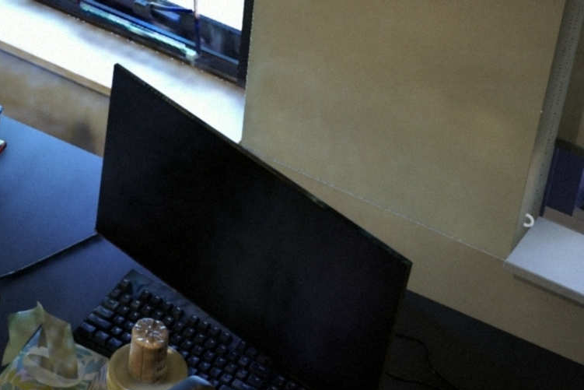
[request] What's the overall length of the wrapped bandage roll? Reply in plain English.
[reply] My estimate is 0.09 meters.
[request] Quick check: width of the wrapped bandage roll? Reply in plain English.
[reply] I'd say 0.05 meters.
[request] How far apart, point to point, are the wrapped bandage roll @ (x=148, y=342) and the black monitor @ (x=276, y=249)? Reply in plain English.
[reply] Close to 0.25 meters.
